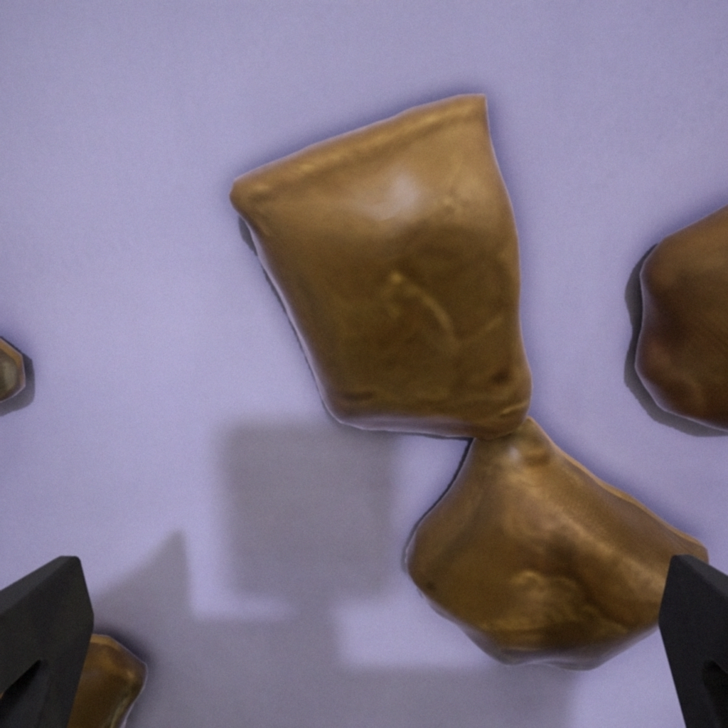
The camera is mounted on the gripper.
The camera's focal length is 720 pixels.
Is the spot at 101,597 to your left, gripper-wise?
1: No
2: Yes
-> 2
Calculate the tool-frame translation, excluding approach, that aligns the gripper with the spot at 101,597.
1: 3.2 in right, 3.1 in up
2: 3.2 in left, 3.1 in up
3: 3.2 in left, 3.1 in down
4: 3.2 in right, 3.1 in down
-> 3
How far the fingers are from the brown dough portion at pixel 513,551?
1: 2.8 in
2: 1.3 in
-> 1
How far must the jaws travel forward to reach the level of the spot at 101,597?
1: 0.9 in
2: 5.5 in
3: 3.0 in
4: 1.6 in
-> 3
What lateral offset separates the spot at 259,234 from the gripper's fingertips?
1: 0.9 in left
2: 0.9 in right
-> 1
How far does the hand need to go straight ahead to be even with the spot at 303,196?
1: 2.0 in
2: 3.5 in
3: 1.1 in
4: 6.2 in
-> 1
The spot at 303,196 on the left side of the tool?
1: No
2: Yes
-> 2
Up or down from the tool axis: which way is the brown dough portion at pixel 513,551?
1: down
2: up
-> 1
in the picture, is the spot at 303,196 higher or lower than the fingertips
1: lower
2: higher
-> 2
